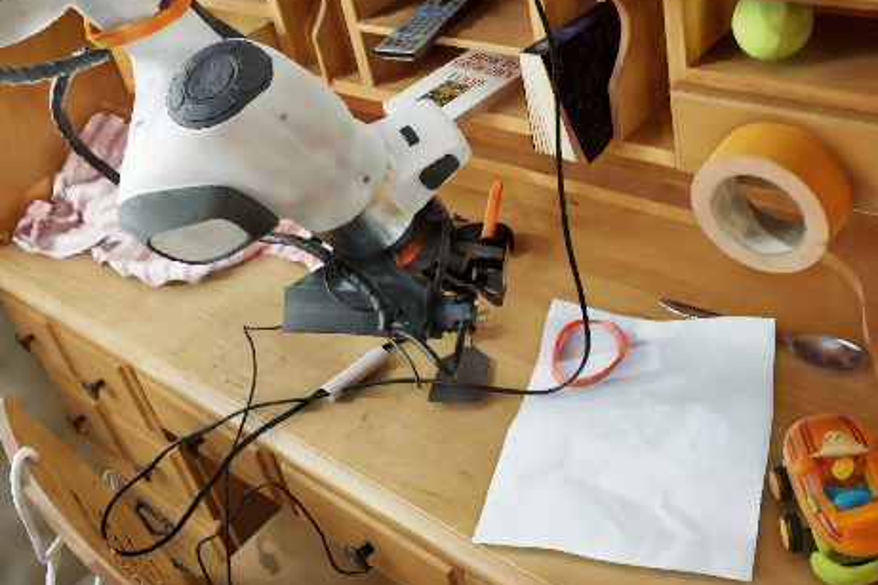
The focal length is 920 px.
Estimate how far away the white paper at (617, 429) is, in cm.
78.5
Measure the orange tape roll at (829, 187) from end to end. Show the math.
Physical size ≈ 12.6 cm
Edges: (726, 253), (820, 141)
Apparent size = √((820 − 726)² + (253 − 141)²) = 146 px
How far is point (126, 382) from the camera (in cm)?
110.2
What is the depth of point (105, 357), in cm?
110.7
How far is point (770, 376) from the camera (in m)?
0.81
